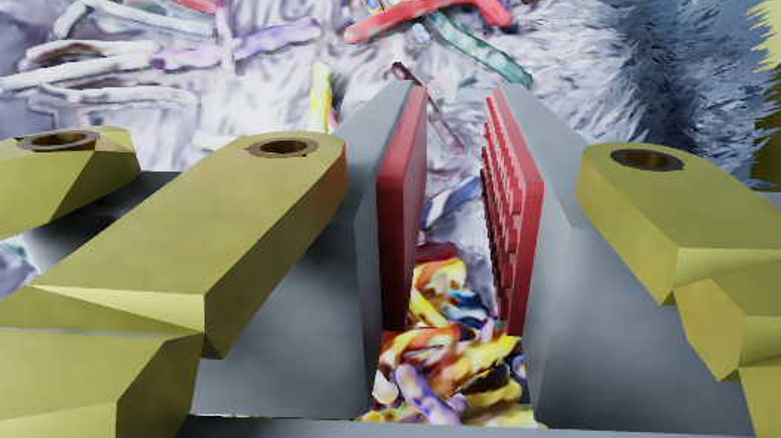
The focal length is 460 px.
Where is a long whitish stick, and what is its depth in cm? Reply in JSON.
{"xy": [120, 95], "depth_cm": 20.1}
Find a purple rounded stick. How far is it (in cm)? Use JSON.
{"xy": [433, 404], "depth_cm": 16.0}
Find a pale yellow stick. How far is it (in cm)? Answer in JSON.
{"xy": [323, 70], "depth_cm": 19.3}
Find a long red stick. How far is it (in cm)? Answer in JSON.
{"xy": [380, 21], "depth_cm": 19.7}
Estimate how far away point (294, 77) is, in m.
0.207
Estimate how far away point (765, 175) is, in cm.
45.0
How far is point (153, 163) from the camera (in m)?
0.205
